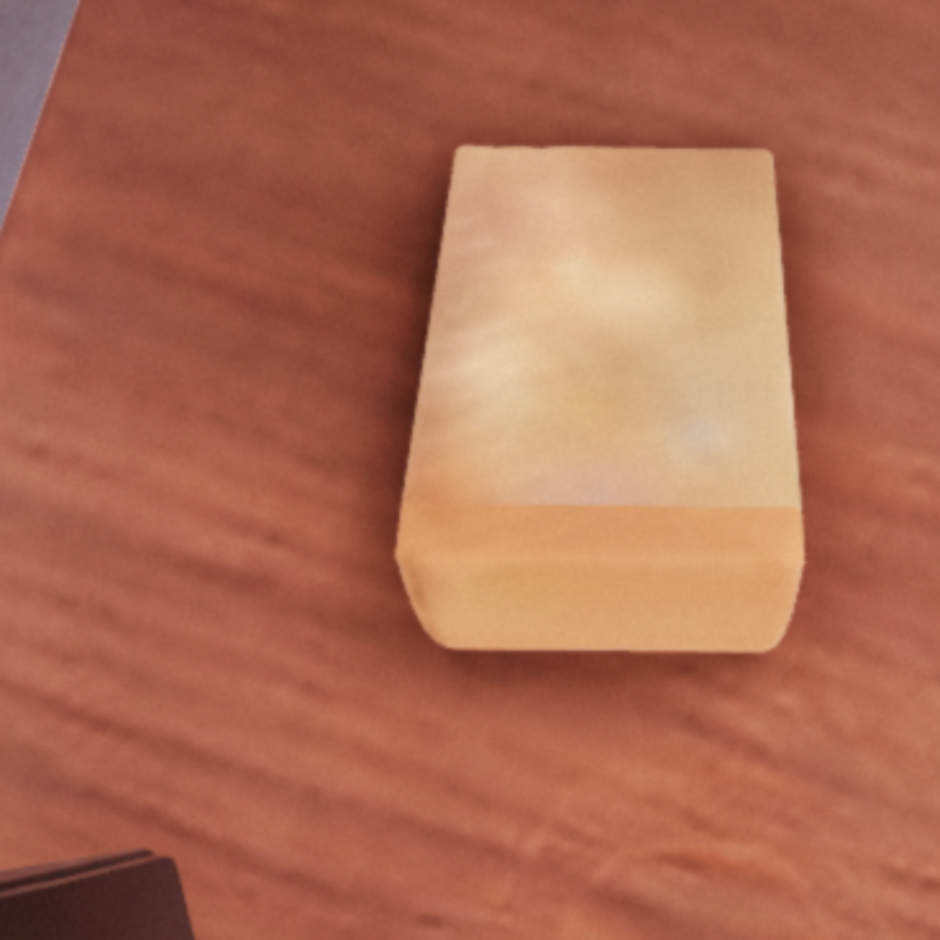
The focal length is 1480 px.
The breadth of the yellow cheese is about 0.037 m.
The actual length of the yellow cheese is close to 0.057 m.
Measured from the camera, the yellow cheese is 0.146 m away.
